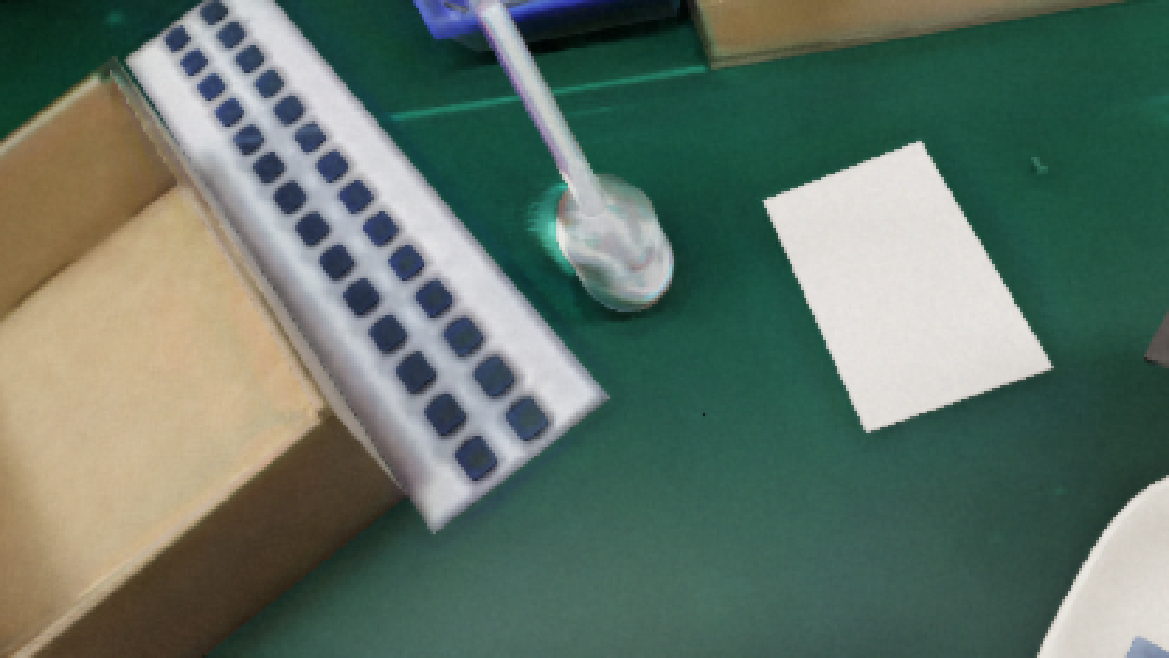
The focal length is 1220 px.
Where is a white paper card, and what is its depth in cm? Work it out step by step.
Pixel: (889, 288)
Endpoints: (818, 324), (985, 250)
Apparent size = √((985 - 818)² + (324 - 250)²) = 183 px
Physical size ≈ 6.1 cm
Distance = focal length · physical size / apparent size = 1220 · 6.1 / 183 = 40.7 cm
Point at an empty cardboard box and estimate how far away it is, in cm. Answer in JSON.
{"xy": [7, 364], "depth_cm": 53.0}
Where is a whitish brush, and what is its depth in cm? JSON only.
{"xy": [594, 206], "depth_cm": 40.4}
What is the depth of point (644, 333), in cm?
43.7
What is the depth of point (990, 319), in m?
0.395
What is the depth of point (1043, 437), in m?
0.373
